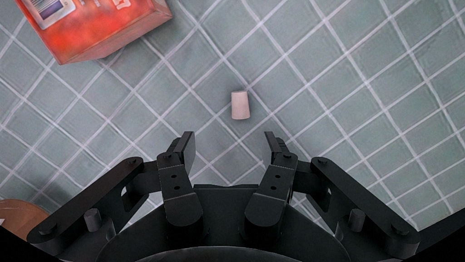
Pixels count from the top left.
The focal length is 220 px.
fingers to the small cork forward along the gripper's axis (centimetres): 5.8
left or right from the fingertips to the small cork: right
in-plane offset from the tool axis to the surface at column 436, row 43 (centimetres; positive means right and up): (20.2, 7.3)
